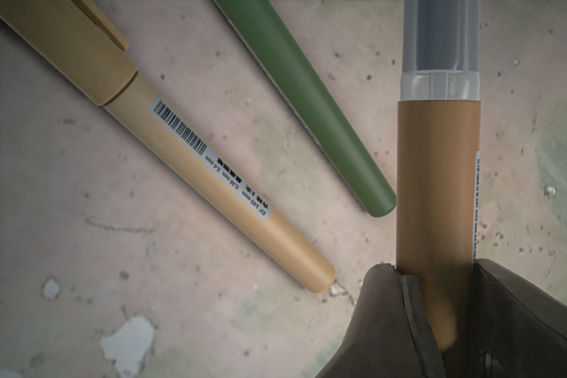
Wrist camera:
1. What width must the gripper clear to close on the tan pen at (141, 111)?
1.1 cm.
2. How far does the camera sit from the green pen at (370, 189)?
19.8 cm.
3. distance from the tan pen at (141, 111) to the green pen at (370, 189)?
7.2 cm.
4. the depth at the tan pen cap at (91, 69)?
15.0 cm.
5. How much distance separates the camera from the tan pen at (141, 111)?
15.8 cm.
